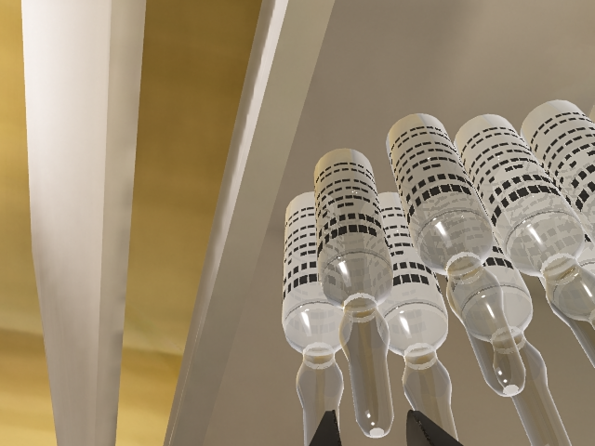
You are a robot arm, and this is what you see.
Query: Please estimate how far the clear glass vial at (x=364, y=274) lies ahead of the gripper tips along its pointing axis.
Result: 27 millimeters
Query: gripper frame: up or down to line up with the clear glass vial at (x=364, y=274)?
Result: Up
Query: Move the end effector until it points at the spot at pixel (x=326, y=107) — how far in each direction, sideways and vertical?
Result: Left: 5 millimeters, up: 55 millimeters
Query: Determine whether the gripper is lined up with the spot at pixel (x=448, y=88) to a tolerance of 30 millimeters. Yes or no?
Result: No
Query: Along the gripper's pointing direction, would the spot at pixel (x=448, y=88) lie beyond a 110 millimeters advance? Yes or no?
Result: No
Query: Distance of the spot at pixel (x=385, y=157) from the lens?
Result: 175 millimeters
